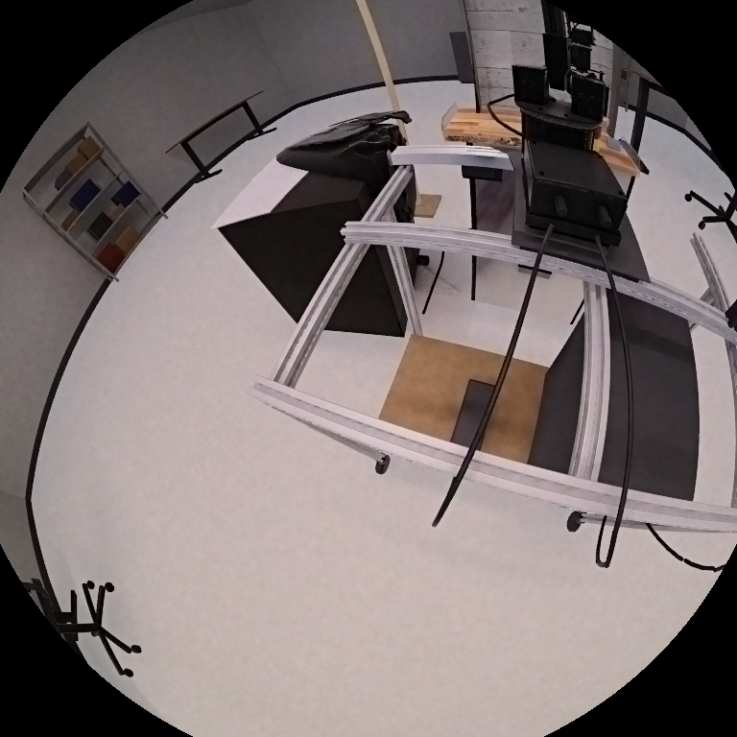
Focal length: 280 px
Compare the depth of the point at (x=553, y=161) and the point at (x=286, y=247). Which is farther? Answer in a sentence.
The more distant is the point at (x=286, y=247).
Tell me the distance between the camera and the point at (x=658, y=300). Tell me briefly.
Depth: 7 inches.
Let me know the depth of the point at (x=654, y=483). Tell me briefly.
Looks like 6 inches.
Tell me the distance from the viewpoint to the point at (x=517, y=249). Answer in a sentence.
The point at (x=517, y=249) sits about 9 inches away.
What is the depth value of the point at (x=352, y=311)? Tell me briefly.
31 inches.
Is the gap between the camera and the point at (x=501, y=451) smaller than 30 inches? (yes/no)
yes
